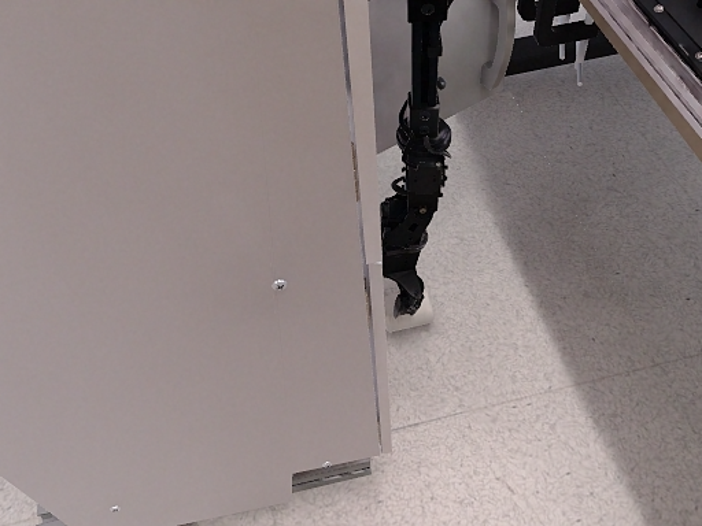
distance camera the spot at pixel x=45, y=373
[cm] No need to be exact. Just the number.
Answer:
41
How far away from the viewer does the spot at pixel x=481, y=258 sit? [cm] No need to be exact. Just the number.
Answer:
88
I'd like the distance from the camera to the spot at pixel x=657, y=303. [cm] No need to be exact. Just the number.
Answer:
82
Depth reading at the spot at pixel x=366, y=122? [cm] No need to be exact. Just the number.
Answer:
30
I want the depth gap: how far behind the spot at pixel x=80, y=280 is the spot at pixel x=657, y=371? [cm] No need to be exact. Just the number.
Answer:
41
Give an estimate of the distance between the spot at pixel x=657, y=371 and the spot at pixel x=657, y=303. [cm] No need to be exact. Just the number.
Answer:
10
The spot at pixel x=351, y=374 is how far from the camera? [cm] No need to be exact. Just the number.
Answer:
49
